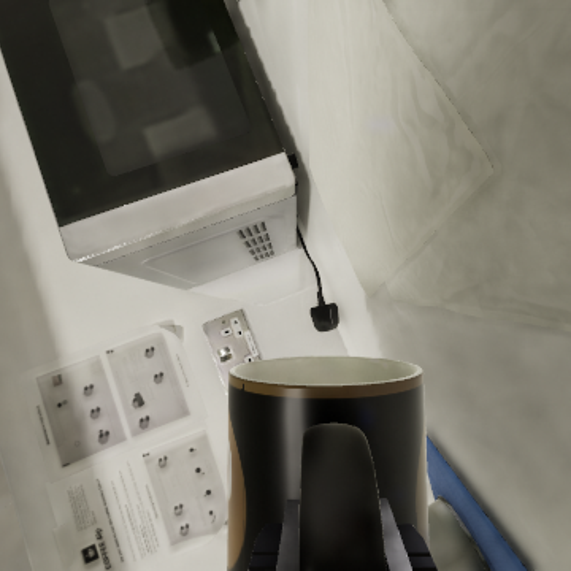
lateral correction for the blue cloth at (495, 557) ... Right.
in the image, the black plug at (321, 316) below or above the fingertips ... Above.
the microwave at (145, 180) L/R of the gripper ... Left.
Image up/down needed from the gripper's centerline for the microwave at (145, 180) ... Up.
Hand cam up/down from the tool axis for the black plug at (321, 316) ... Up.
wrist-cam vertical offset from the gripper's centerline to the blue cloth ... Down by 0.107 m.
